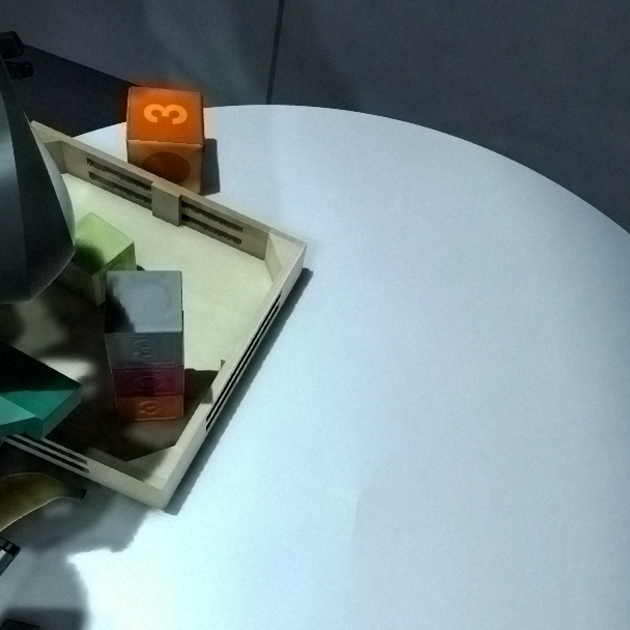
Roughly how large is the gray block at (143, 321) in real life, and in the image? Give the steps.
Physical size ≈ 7.5 cm
Edge pixels: (143, 270), (143, 367)
Size in the image = 367 - 270 = 97 px
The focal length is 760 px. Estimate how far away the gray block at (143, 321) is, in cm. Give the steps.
Depth = focal length * physical size / size in the image = 760 * 7.5 / 97 = 58.8 cm
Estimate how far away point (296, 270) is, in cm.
77.3
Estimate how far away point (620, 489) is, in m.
0.761
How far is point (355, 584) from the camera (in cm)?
64.7
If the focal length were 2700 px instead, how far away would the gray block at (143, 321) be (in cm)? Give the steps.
Depth = focal length * physical size / size in the image = 2700 * 7.5 / 97 = 208.8 cm
